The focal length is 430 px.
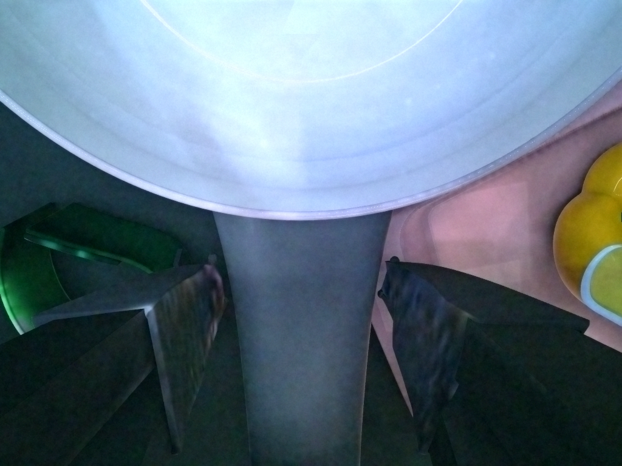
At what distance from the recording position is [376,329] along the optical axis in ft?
0.369

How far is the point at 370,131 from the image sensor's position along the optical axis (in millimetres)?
84

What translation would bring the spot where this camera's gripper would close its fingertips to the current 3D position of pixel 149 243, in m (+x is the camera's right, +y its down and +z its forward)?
(-0.039, -0.007, 0.023)

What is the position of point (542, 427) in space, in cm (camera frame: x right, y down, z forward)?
(2.0, 1.7, 3.6)

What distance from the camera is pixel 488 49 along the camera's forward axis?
0.080 meters

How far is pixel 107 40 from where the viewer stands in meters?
0.080

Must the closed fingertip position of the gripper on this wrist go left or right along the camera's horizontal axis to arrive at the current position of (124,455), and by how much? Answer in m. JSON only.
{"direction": "left", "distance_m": 0.022}

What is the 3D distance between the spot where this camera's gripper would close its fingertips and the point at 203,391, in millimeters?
74

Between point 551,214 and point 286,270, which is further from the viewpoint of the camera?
point 551,214

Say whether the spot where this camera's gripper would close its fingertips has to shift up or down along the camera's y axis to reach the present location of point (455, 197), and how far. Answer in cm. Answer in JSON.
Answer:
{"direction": "up", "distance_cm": 1.8}

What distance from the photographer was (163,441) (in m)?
0.061

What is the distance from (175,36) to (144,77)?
0.010 meters

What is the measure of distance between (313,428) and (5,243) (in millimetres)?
80

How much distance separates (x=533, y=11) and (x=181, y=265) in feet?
0.255

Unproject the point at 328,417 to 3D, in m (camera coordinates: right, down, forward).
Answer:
(0.003, 0.033, 0.076)

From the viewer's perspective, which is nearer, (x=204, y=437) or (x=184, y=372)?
(x=184, y=372)

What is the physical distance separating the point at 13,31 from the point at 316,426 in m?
0.084

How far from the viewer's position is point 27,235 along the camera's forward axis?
0.314ft

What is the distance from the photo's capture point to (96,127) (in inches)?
2.79

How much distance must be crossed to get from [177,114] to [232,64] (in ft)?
0.049

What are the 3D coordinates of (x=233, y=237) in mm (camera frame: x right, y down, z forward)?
(-13, 1, 72)

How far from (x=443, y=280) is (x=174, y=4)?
7.1 cm

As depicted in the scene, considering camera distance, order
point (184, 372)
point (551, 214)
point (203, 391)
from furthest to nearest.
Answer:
point (203, 391) > point (551, 214) > point (184, 372)

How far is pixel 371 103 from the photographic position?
0.279 ft

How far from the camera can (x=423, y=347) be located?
6.2 cm

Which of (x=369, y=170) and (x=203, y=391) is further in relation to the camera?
(x=203, y=391)

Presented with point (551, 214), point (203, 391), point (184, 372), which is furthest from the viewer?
point (203, 391)
